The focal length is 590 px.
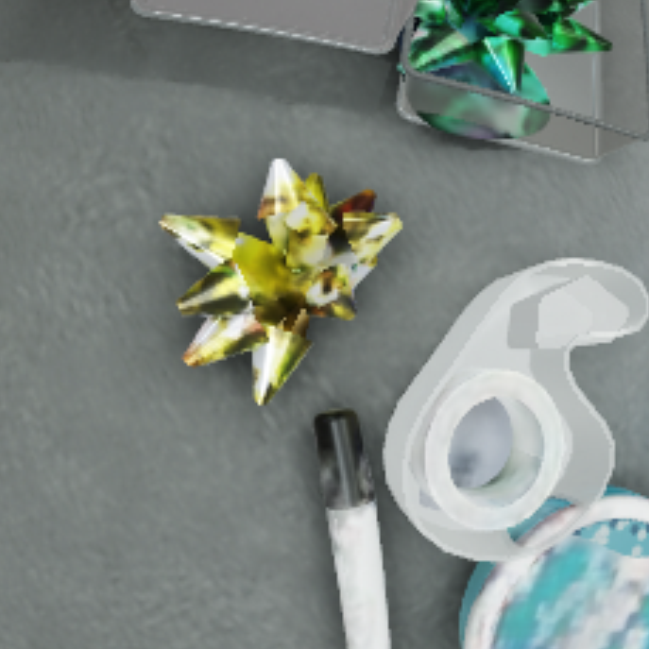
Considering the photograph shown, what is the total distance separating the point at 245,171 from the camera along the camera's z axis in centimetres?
16.8

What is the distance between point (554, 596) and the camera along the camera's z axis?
0.470ft

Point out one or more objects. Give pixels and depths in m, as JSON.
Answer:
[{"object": "teal disc", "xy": [636, 588], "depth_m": 0.145}, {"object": "gold bow", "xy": [253, 287], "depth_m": 0.151}]

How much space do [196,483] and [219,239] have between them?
2.74 inches

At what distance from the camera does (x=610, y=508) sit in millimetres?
145

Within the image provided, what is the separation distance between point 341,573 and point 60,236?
12.6 centimetres

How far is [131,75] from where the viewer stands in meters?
0.17

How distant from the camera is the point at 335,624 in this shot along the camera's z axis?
0.524 ft

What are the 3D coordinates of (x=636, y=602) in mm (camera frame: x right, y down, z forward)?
(90, 85, 144)

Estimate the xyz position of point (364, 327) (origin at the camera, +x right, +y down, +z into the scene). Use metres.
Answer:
(0.011, 0.001, 0.167)

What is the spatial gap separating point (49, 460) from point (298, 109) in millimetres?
131

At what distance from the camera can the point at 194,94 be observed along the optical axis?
16.9cm

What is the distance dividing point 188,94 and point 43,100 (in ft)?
0.16

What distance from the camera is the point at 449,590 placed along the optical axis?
6.39 inches

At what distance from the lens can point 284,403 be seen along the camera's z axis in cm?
16.4
